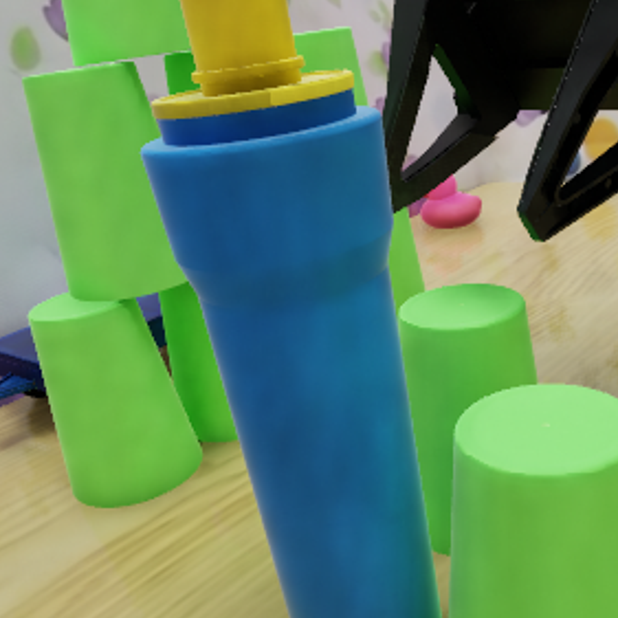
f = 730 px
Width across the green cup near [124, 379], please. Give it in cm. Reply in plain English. The green cup near [124, 379] is approximately 5.1 centimeters in width.
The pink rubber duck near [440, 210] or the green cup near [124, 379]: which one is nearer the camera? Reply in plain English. Looking at the pink rubber duck near [440, 210] and the green cup near [124, 379], what sits nearer the lens is the green cup.
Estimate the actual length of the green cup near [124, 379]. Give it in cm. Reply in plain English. At full length, the green cup near [124, 379] measures close to 8.8 centimeters.
